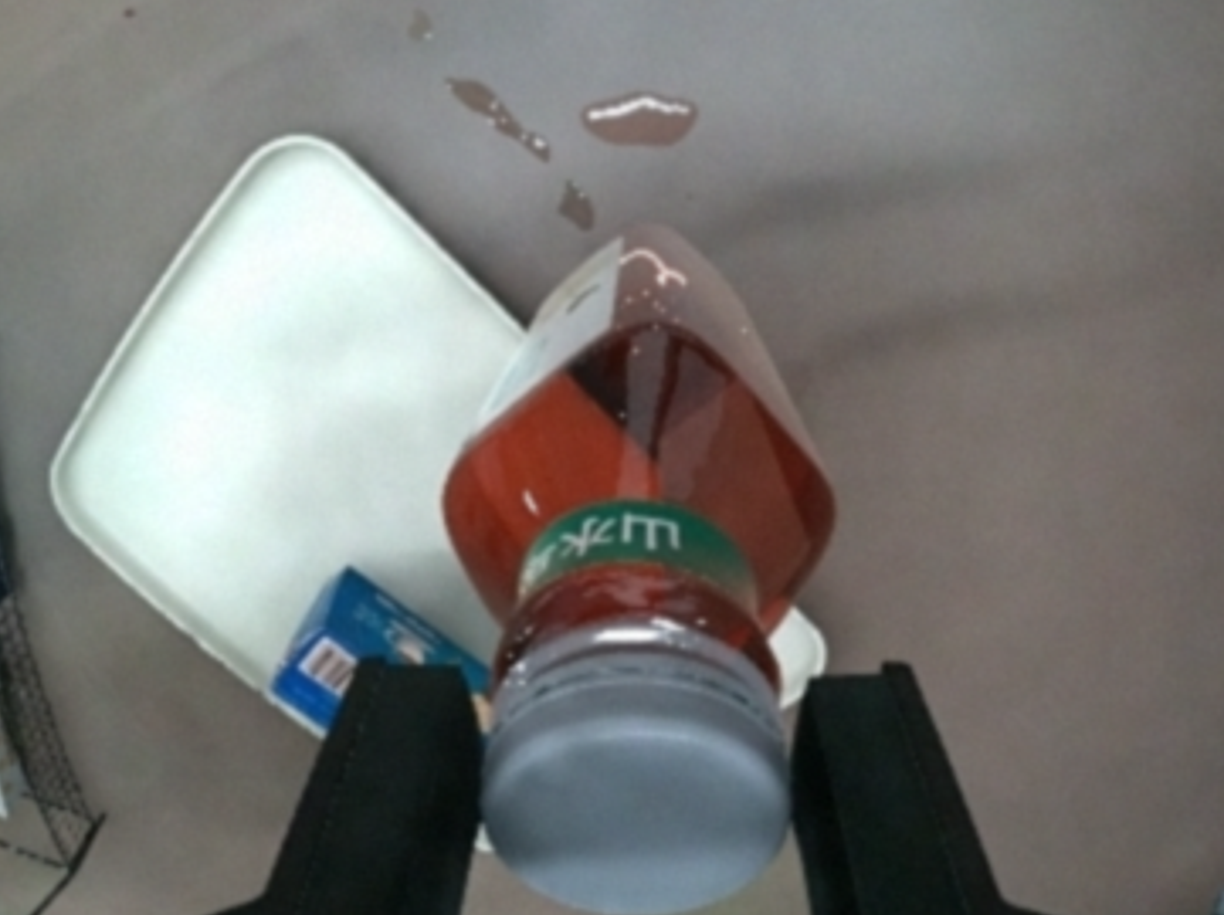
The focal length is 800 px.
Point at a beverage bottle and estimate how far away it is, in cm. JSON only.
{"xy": [642, 493], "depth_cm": 13.0}
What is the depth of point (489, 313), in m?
0.329
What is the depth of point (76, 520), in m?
0.365
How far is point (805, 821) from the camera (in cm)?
9.2
